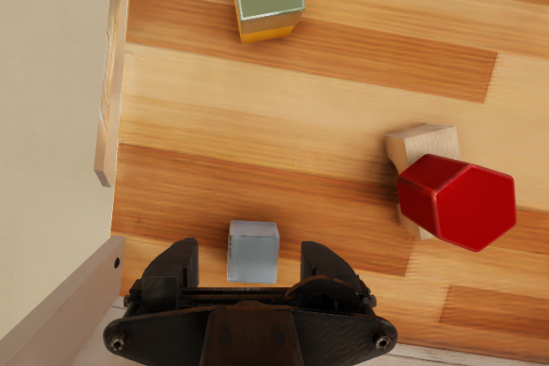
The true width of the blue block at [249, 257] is 29 millimeters.
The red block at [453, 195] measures 37 millimeters across.
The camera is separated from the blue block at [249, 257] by 213 millimeters.
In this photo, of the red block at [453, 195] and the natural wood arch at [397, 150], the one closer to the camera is the red block.
